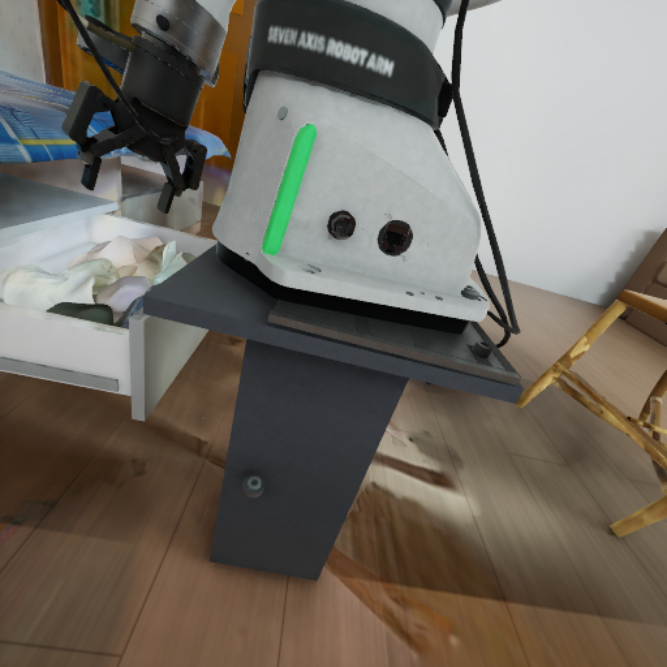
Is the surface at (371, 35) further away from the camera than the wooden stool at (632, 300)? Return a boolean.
false
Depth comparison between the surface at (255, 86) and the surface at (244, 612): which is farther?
surface at (244, 612)
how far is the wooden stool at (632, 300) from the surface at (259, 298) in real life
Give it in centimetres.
85.0
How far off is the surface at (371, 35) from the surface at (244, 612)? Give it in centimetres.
52.2
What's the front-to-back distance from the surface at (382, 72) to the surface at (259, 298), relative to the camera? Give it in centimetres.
4.8
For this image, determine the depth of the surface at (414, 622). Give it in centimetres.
41.8
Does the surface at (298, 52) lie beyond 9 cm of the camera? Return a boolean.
true
